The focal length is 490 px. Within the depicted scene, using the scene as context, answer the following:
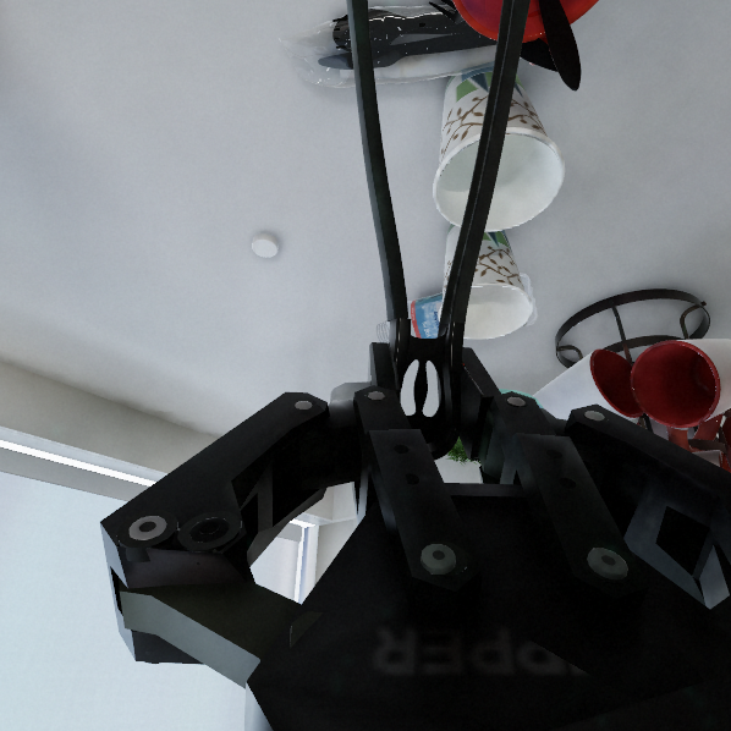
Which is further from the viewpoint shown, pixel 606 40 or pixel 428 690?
pixel 606 40

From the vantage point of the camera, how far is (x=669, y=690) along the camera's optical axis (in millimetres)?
63

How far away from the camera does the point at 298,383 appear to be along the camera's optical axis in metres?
0.841

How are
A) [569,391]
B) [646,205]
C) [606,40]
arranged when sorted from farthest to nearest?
[569,391] → [646,205] → [606,40]

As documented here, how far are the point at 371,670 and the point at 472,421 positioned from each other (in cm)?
8.7

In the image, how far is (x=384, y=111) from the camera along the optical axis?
1.368 feet

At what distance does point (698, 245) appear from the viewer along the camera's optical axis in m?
0.542

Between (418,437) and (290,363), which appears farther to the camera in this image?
(290,363)

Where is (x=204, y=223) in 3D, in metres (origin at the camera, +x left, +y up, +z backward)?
(0.174, 0.154, -0.531)

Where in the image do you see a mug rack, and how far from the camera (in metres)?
[674,293], 0.602 metres

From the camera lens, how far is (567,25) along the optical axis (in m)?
0.253

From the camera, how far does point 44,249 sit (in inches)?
22.55

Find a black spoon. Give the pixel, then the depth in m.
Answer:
(553, 16), 0.258 m

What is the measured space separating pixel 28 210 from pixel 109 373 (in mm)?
361

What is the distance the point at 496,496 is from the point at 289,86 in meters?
0.401

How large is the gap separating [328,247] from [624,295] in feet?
1.213

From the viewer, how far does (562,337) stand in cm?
70.4

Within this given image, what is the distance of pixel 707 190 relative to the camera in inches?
18.86

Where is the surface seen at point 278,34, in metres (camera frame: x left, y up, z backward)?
(0.066, 0.248, -0.366)
